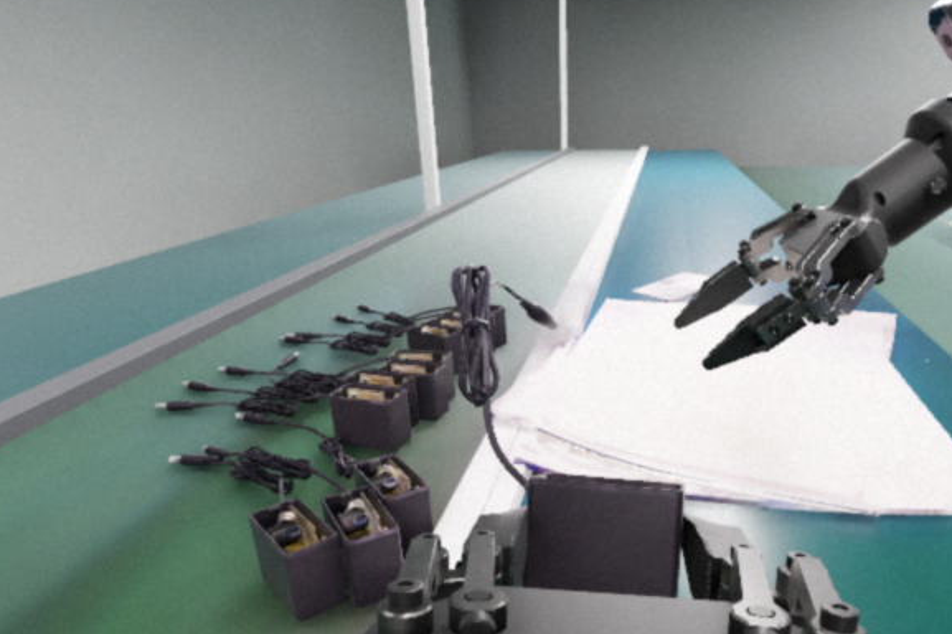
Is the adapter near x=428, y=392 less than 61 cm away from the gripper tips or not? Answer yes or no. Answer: yes
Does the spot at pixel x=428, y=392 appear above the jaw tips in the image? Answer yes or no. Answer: Yes.
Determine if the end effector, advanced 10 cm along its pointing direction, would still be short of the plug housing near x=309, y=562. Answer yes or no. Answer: no
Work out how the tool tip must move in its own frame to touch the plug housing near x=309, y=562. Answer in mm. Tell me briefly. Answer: It's 137 mm left, 47 mm down and 74 mm forward.
